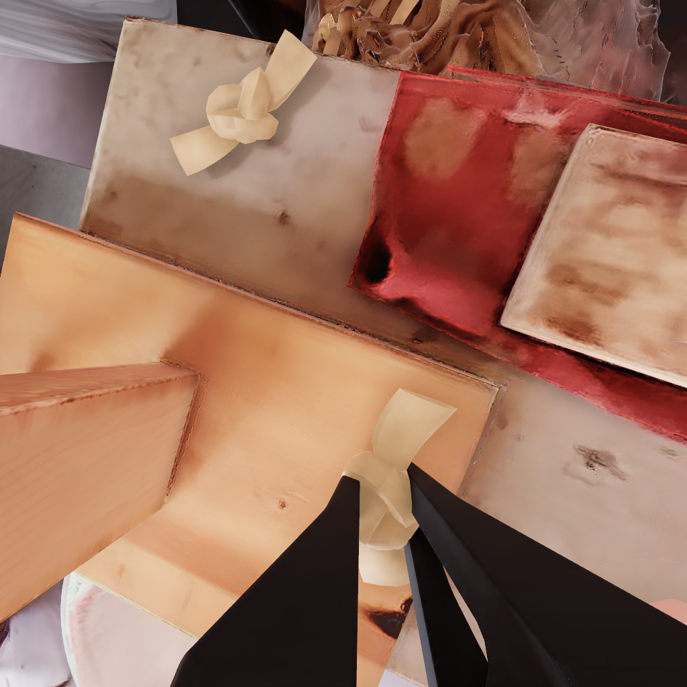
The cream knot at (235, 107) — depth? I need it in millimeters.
130 mm.

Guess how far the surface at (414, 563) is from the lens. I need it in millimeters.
85 mm.

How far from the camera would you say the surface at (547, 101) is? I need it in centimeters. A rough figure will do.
12 cm.

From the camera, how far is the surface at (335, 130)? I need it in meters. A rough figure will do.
0.14 m.

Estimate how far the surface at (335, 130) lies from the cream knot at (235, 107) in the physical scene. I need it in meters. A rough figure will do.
0.04 m.

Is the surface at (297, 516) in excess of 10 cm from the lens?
Yes.

